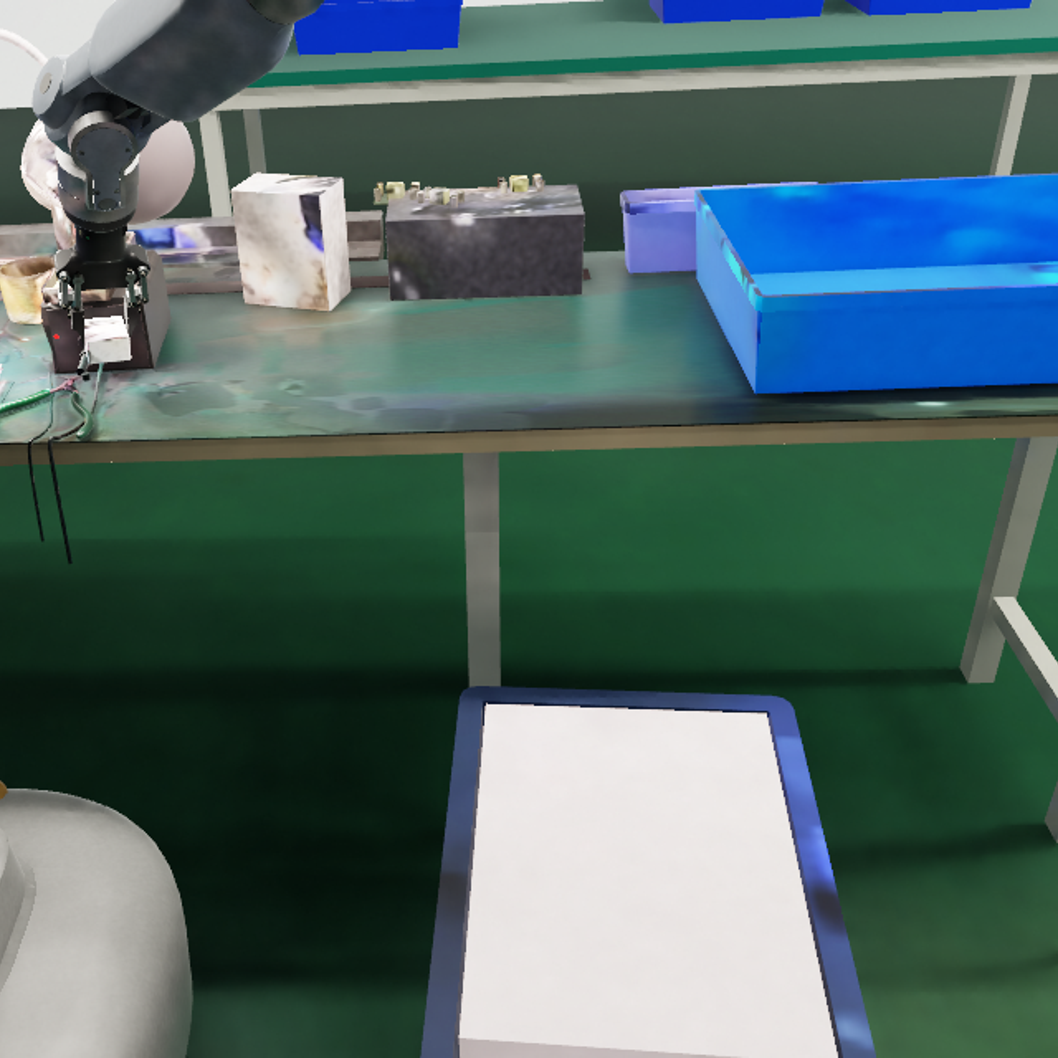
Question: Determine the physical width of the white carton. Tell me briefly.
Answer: About 14 centimeters across.

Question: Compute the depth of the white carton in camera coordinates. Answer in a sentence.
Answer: Its depth is about 151 centimeters.

